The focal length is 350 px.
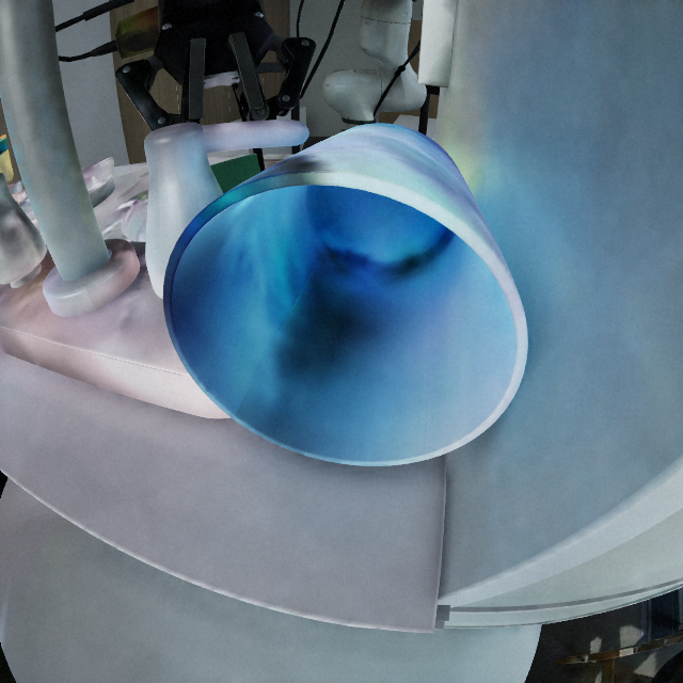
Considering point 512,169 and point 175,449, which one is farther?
point 175,449

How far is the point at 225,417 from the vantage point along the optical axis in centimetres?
8.4

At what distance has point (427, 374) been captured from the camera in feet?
0.242

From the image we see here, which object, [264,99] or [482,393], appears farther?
[264,99]

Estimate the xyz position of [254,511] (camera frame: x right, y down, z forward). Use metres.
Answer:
(-0.019, 0.036, 0.067)

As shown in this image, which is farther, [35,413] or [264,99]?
[264,99]

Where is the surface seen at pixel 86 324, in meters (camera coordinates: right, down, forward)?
(-0.076, -0.005, 0.085)

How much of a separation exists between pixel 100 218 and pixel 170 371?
0.621 ft

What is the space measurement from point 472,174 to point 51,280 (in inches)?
5.51

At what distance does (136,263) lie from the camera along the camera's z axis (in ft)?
0.338

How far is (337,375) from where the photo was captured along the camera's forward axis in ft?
0.268

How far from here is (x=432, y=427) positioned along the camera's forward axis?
62 mm

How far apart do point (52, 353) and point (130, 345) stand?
36 mm

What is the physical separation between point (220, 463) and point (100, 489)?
0.107 ft

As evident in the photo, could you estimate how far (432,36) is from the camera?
13.6 cm

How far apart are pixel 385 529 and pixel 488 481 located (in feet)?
0.091

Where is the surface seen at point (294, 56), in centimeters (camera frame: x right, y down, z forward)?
(-3.2, -19.3, 18.0)

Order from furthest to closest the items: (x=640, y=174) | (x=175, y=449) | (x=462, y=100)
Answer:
1. (x=462, y=100)
2. (x=175, y=449)
3. (x=640, y=174)

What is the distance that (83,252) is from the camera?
86 mm

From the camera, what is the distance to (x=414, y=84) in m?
0.650

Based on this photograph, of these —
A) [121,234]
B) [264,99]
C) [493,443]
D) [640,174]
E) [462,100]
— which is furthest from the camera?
[264,99]

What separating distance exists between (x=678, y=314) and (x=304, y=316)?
0.266ft

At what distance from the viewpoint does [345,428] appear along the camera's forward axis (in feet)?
0.233
